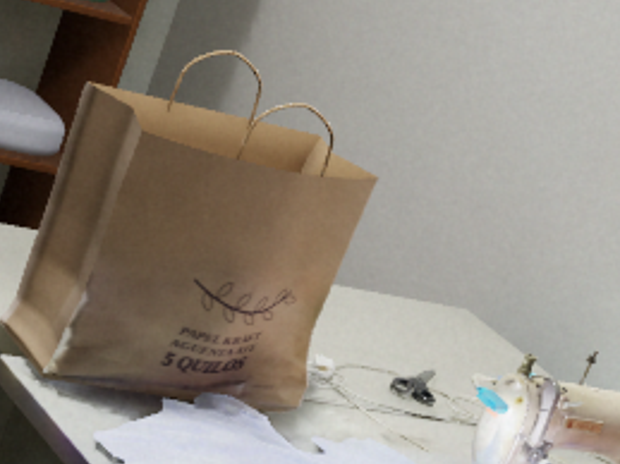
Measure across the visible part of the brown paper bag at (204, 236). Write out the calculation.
True size ~ 43.0 cm
Edge pixels: (52, 185), (334, 280)
Size in pixels = sqrt((334 - 52)**2 + (280 - 185)**2) = 298 px
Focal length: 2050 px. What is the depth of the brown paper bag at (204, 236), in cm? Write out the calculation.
Depth = focal length * true size / size in pixels = 2050 * 43.0 / 298 = 295.8 cm
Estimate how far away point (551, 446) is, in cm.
287.6
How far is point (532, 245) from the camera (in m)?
4.085
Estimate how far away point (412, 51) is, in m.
4.504
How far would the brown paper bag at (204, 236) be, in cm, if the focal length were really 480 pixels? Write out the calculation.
Depth = focal length * true size / size in pixels = 480 * 43.0 / 298 = 69.3 cm
